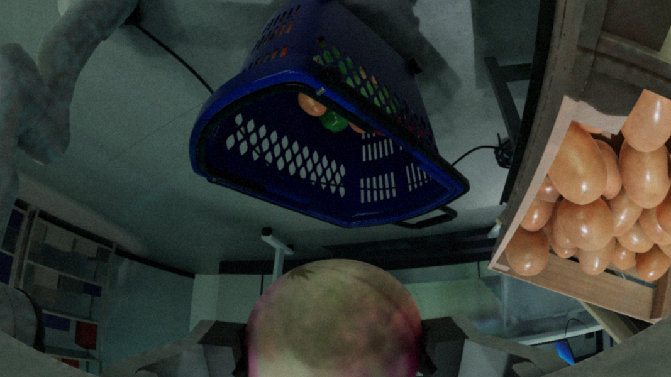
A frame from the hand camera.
How far apart are the fingertips and the blue shopping basket at [266, 83]? Measure in centimetres. Round it.
The blue shopping basket at [266, 83] sits 28 centimetres from the gripper's fingertips.
